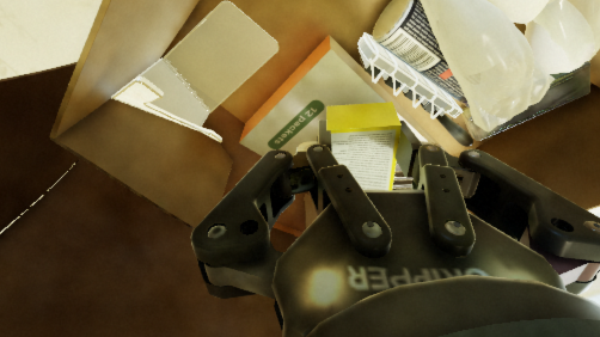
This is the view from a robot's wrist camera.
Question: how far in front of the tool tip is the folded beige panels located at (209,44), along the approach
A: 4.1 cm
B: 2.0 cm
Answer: A

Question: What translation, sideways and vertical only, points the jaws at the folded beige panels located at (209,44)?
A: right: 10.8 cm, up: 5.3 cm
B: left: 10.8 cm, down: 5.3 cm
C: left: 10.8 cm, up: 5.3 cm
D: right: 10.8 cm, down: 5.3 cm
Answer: C

